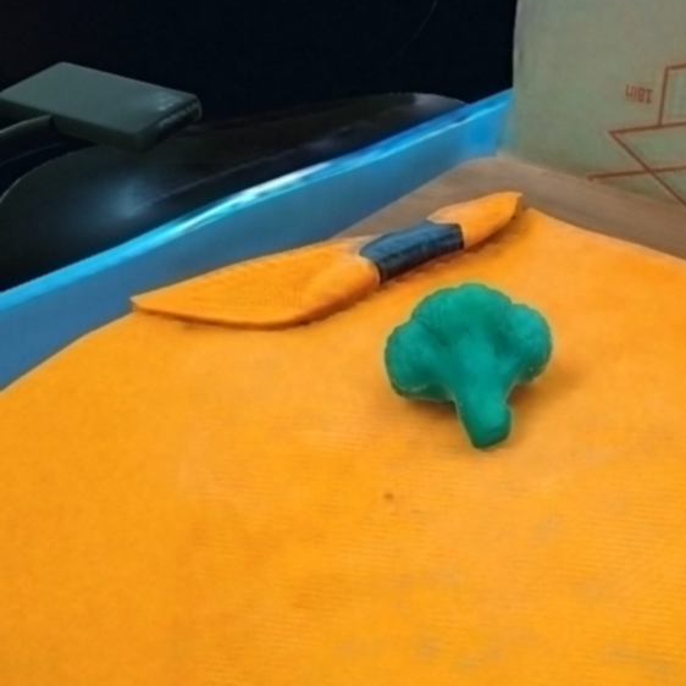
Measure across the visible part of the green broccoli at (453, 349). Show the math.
Actual span ≈ 4.2 cm
Endpoints: (404, 323), (518, 385)
Apparent span = sqrt((518 - 404)^2 + (385 - 323)^2) = 130 px
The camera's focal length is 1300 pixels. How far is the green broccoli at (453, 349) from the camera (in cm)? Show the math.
Depth = focal length * actual span / apparent span = 1300 * 4.2 / 130 = 42.0 cm
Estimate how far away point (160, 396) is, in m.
0.456
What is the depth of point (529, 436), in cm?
41.3
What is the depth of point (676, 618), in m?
0.339
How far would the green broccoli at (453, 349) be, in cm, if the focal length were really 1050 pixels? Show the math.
Depth = focal length * actual span / apparent span = 1050 * 4.2 / 130 = 33.9 cm
